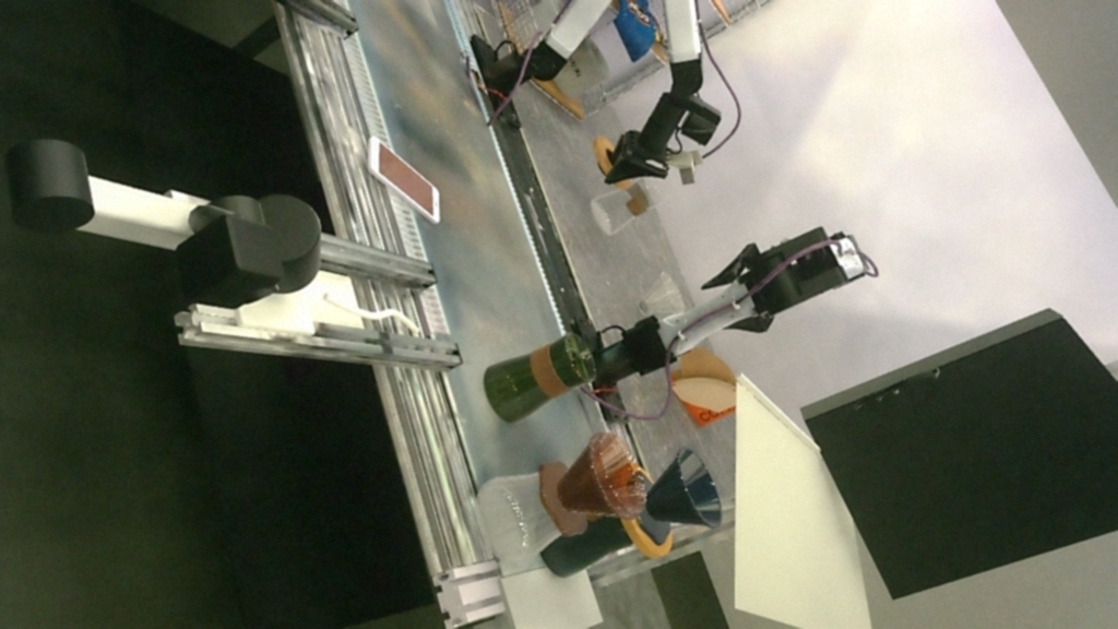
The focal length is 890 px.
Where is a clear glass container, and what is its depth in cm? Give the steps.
Location: (610, 203)
Endpoints: (595, 220), (657, 189)
Size in the image = √((657 − 595)² + (220 − 189)²) = 69 px
True size ≈ 15.4 cm
Depth = focal length × true size / size in the image = 890 × 15.4 / 69 = 198.6 cm
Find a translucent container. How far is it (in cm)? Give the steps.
Location: (518, 514)
Endpoints: (499, 477), (531, 559)
Size in the image = √((531 − 499)² + (559 − 477)²) = 88 px
True size ≈ 10.4 cm
Depth = focal length × true size / size in the image = 890 × 10.4 / 88 = 105.2 cm
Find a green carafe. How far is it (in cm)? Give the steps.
Location: (549, 372)
Endpoints: (489, 402), (590, 351)
Size in the image = √((590 − 489)² + (402 − 351)²) = 113 px
True size ≈ 15.4 cm
Depth = focal length × true size / size in the image = 890 × 15.4 / 113 = 121.3 cm
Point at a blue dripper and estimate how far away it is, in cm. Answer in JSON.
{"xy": [701, 500], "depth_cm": 112.6}
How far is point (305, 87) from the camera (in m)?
1.19
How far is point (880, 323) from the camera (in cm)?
210.8
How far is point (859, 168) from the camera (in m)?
2.18
